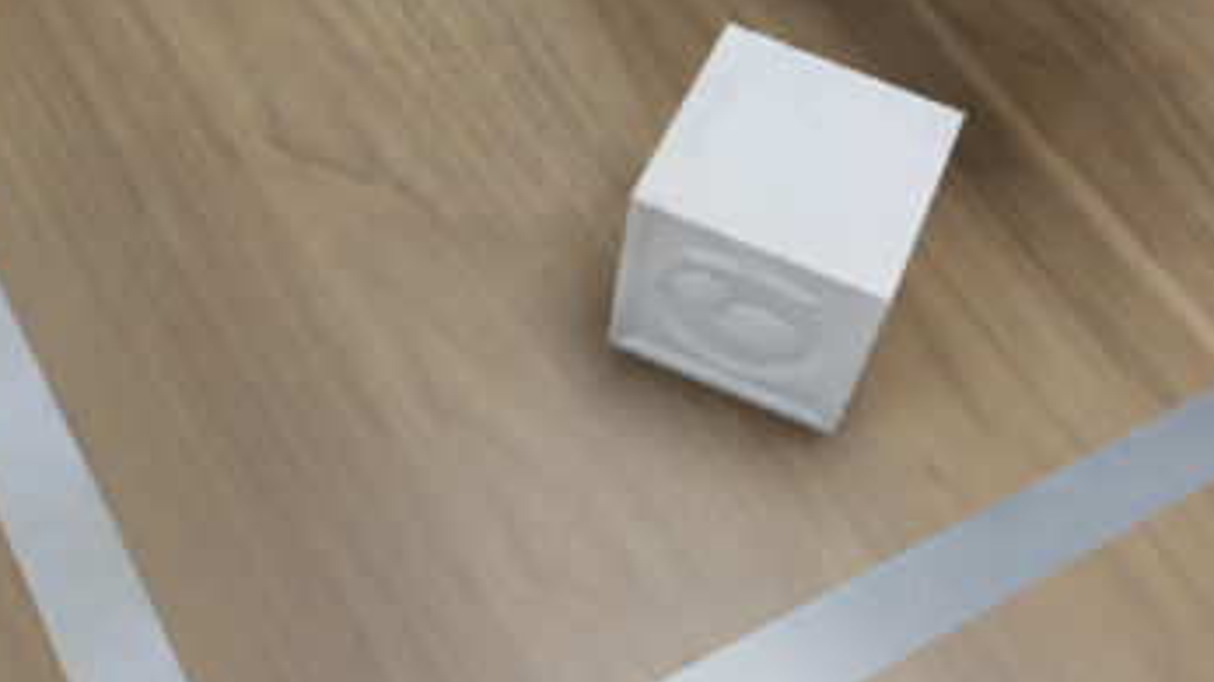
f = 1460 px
Question: Can the hand, opened 100mm, get around the white block? Reply YES or NO.
Answer: YES

